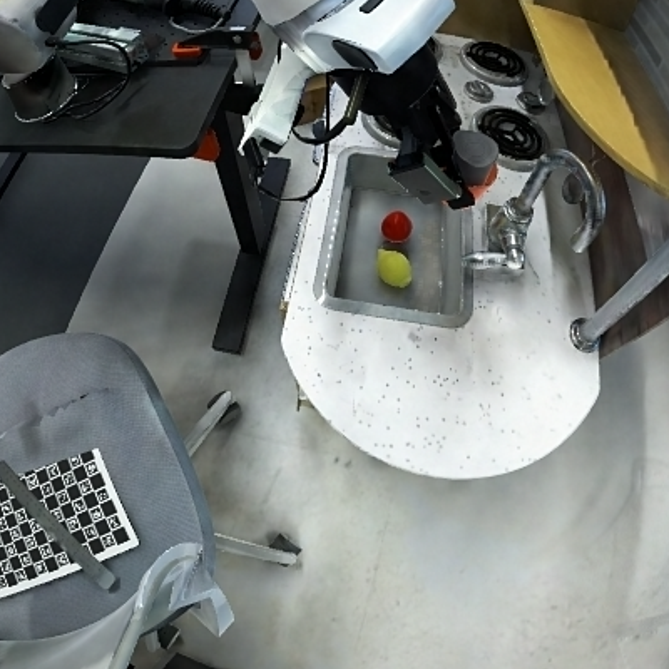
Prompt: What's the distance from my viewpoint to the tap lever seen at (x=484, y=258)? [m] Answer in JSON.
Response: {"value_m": 0.49}

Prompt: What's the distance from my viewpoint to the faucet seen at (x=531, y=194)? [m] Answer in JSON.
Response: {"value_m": 0.44}

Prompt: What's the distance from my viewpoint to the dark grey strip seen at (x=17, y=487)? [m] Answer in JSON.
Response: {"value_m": 0.50}

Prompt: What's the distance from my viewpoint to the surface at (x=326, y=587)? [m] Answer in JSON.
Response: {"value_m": 0.88}

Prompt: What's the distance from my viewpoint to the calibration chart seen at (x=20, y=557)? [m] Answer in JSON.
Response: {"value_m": 0.47}

